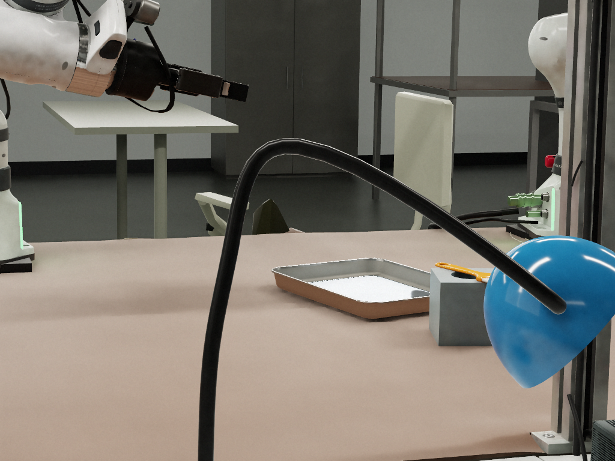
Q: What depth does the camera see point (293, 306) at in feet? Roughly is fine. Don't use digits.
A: six feet
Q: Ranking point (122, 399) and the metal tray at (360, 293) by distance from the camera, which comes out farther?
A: the metal tray at (360, 293)
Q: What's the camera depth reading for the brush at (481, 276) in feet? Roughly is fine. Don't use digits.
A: five feet
